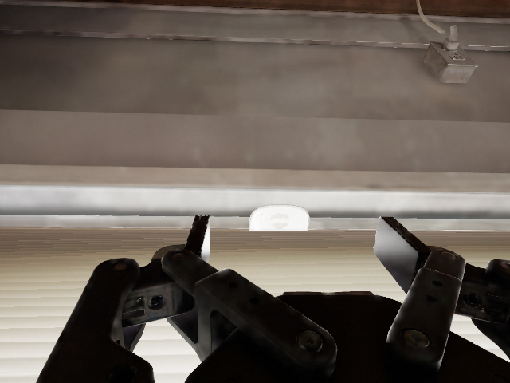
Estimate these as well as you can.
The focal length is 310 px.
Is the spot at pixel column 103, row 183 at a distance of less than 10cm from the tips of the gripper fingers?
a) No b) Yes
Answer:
a) No
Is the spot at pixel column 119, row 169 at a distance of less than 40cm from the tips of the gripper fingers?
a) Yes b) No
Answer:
a) Yes
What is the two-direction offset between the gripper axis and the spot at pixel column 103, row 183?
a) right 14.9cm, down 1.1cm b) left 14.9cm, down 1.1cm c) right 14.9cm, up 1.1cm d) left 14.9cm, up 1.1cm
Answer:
b) left 14.9cm, down 1.1cm
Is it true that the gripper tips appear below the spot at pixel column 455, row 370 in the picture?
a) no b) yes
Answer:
a) no
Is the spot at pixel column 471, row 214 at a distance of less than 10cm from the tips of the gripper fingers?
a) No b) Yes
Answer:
a) No
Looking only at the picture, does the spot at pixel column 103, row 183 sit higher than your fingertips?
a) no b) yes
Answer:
b) yes
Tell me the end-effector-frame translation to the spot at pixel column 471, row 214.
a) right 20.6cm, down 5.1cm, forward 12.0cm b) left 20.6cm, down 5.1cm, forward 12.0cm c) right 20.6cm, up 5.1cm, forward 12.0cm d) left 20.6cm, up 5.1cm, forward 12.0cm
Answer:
a) right 20.6cm, down 5.1cm, forward 12.0cm
